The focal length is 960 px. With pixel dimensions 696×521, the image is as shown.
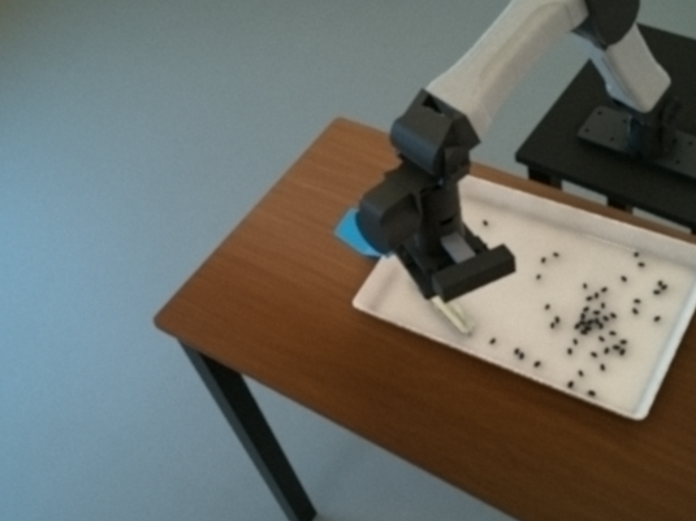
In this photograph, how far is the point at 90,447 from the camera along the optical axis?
6.986 feet

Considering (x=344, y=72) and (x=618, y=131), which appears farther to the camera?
(x=344, y=72)

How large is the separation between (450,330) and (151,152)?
1.603 meters

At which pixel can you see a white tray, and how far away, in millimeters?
[623,387], 1171 millimeters

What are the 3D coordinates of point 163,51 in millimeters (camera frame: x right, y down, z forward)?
(-565, -641, 2922)

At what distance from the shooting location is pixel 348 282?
53.01 inches

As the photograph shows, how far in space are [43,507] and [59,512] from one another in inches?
1.63

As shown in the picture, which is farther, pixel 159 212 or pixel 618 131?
pixel 159 212

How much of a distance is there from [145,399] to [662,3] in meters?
1.729

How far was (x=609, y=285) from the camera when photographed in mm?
1261

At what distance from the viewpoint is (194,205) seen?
250.9cm

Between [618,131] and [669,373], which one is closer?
[669,373]

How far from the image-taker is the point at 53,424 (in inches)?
86.00

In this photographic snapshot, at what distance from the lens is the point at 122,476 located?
2071 millimetres

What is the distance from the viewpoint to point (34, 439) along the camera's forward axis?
216.9 cm

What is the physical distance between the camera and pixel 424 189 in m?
1.036

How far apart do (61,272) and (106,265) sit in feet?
0.395

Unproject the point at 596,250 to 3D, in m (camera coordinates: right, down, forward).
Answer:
(0.334, -0.014, 1.298)
